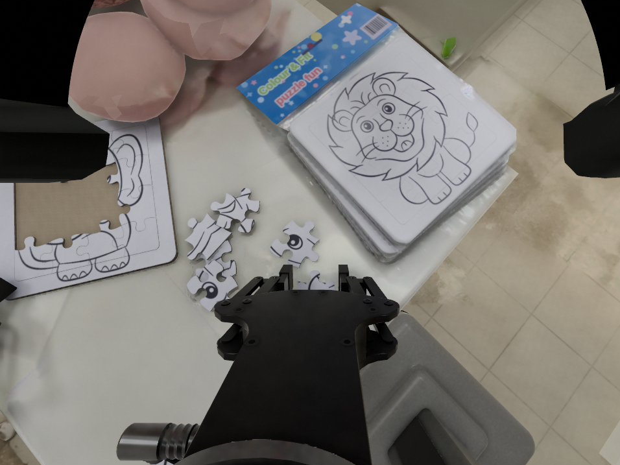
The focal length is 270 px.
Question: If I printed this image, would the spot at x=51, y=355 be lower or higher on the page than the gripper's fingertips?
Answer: lower

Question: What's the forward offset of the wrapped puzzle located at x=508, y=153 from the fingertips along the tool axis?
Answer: ~3.8cm

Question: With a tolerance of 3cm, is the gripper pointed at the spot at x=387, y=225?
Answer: no

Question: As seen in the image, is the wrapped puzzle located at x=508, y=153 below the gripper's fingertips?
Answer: no

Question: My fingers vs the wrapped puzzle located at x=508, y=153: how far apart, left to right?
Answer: right by 15.8cm

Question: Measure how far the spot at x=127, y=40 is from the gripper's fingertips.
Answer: ~22.3cm

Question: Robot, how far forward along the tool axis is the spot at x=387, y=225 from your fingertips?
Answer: ~1.2cm

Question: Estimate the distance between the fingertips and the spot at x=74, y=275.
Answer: ~18.7cm

